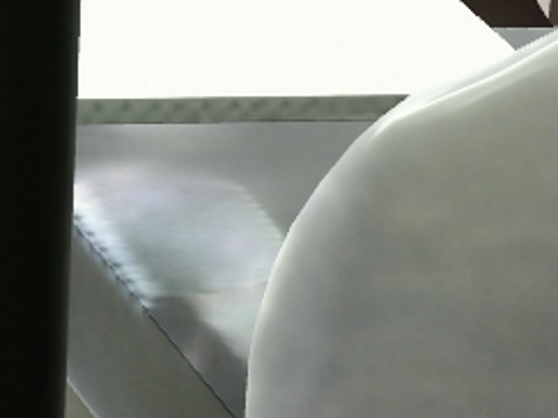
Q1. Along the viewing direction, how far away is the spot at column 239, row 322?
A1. 3.13 m

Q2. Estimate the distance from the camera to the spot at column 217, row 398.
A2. 3.01 m

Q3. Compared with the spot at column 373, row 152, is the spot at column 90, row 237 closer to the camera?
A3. nope

